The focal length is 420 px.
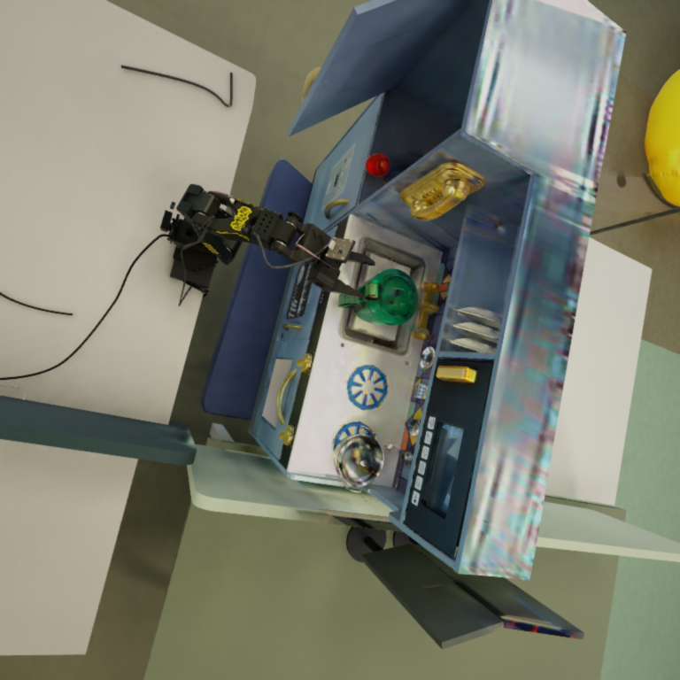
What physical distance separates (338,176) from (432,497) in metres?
0.75

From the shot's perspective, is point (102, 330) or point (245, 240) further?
point (102, 330)

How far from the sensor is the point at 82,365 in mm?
792

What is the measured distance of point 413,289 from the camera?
2.500ft

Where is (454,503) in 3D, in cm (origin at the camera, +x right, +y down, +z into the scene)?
(14.7, 21.0, 53.7)

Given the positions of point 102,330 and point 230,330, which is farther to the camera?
point 230,330

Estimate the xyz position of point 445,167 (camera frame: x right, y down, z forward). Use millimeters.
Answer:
(149, -242, 588)

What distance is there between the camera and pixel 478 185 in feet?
1.98

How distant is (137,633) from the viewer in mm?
1491

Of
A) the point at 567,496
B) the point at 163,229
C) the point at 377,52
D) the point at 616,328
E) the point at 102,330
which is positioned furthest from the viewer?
the point at 616,328

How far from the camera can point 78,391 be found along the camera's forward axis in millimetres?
789

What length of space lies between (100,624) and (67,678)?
0.602 ft

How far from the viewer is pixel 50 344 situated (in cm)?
77.3

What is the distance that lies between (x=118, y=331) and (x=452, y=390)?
640mm

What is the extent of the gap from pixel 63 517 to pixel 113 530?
0.301 feet

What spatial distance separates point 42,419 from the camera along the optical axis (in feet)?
2.12

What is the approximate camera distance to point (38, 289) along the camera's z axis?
2.519ft
